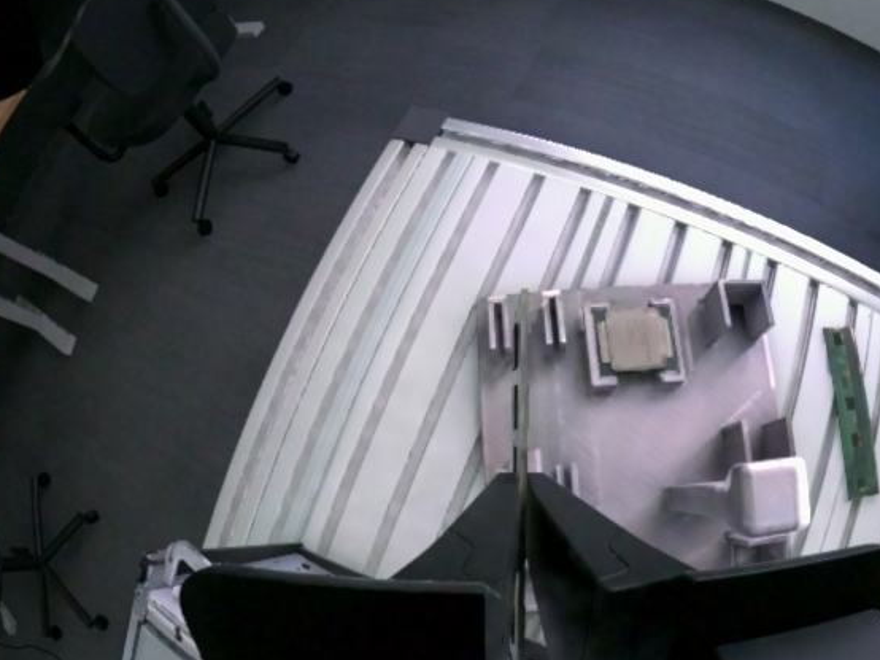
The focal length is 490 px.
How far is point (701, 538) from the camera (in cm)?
30.2
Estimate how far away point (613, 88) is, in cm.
132.7
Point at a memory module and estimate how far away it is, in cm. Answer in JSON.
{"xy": [858, 430], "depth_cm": 31.1}
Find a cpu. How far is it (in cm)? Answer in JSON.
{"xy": [652, 349], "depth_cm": 31.6}
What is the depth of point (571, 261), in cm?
35.7
